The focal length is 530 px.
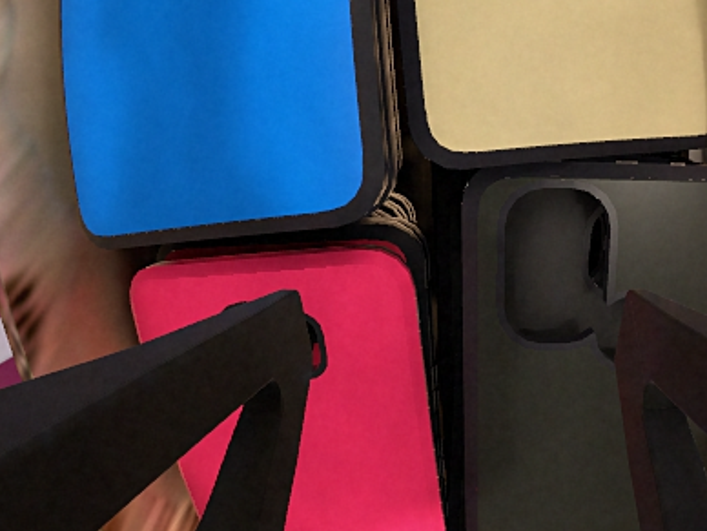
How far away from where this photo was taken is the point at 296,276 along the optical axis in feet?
0.371

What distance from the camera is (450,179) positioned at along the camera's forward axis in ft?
0.427

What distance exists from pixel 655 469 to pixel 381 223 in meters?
0.081

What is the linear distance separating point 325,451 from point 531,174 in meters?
0.080

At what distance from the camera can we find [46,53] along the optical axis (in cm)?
10.6

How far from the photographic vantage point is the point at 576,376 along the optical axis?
0.111 metres

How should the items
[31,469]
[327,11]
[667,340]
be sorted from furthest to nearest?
1. [327,11]
2. [667,340]
3. [31,469]

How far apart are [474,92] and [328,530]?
0.114 metres

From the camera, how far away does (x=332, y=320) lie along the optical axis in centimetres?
11.4

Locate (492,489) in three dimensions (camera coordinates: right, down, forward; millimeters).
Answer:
(34, 59, 124)

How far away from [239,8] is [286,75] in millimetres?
17

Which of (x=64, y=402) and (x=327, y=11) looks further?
(x=327, y=11)

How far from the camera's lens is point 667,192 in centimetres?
9.7

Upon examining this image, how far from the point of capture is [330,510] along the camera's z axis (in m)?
0.127

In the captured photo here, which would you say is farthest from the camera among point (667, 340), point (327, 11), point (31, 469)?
point (327, 11)

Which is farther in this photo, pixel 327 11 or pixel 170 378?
pixel 327 11

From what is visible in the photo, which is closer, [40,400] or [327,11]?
[40,400]

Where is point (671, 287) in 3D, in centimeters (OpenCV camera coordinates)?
(7.0, 0.5, 10.1)

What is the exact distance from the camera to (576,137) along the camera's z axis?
0.096 meters

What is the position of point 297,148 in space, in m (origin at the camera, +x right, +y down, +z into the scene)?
(-0.011, -0.021, 0.094)

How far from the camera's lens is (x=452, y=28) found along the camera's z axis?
9.4cm

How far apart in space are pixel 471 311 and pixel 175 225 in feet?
0.219

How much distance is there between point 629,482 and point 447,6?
4.81 inches
